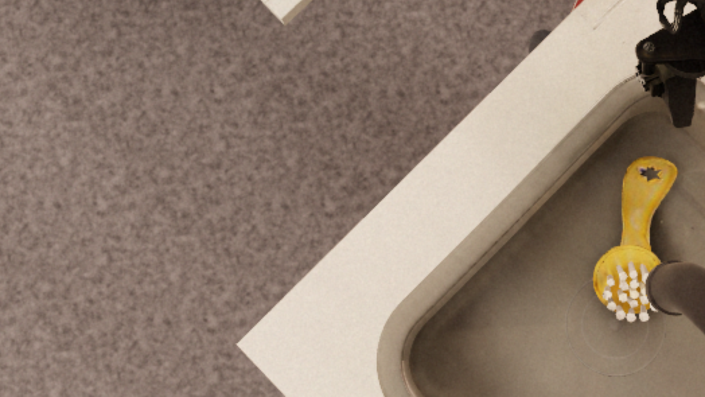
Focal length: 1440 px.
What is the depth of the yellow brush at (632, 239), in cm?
85.2
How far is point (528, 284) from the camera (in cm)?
83.8
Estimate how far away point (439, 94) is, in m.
1.437
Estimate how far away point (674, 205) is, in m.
0.844
